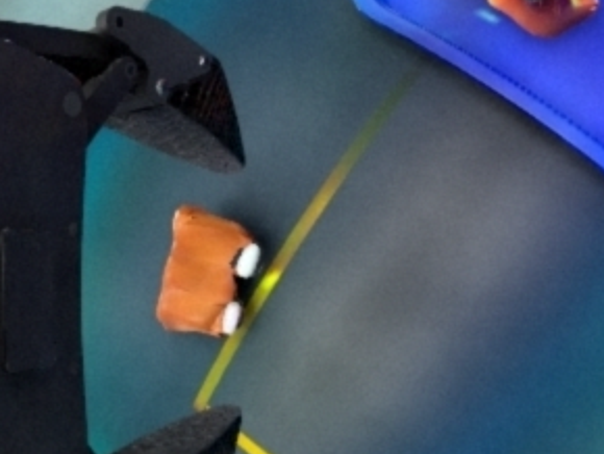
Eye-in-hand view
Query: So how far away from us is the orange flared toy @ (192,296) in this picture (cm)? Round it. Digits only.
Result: 24
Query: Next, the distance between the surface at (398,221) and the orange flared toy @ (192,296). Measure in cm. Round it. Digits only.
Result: 11
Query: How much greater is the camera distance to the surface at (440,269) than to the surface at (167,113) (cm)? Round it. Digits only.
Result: 9
